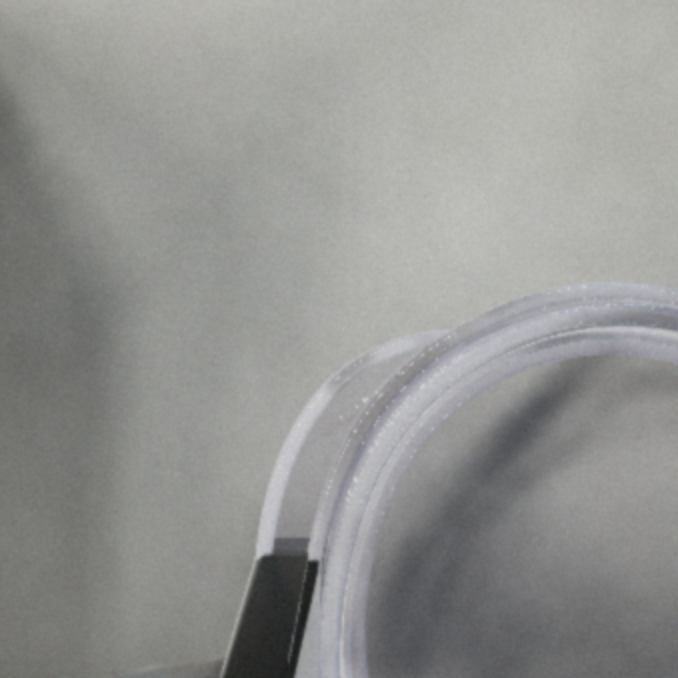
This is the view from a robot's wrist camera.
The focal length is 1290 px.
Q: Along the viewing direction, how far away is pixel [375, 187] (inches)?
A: 6.5 in
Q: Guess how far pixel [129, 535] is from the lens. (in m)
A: 0.173 m
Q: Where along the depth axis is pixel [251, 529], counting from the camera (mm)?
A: 172 mm
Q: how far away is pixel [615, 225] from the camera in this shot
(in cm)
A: 16.4 cm
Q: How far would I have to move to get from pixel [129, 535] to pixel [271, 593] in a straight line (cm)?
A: 4.1 cm
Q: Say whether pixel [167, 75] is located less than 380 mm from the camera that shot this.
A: yep
